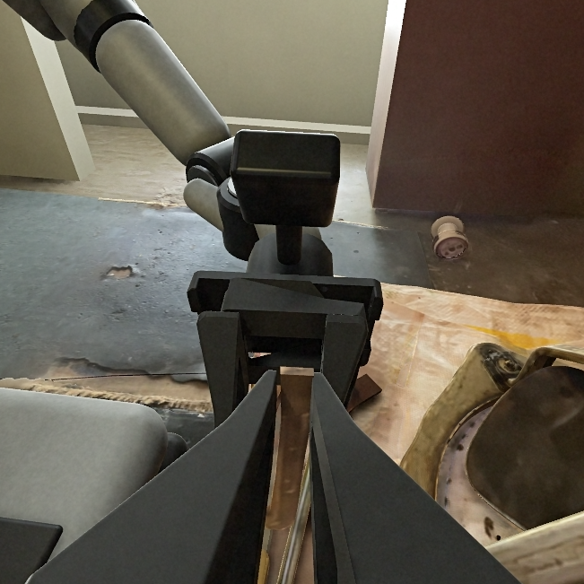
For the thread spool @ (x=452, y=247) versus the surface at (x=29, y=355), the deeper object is the thread spool @ (x=452, y=247).
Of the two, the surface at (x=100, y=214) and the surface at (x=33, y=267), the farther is the surface at (x=100, y=214).
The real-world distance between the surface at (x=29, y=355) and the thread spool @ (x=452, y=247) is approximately 968 mm.
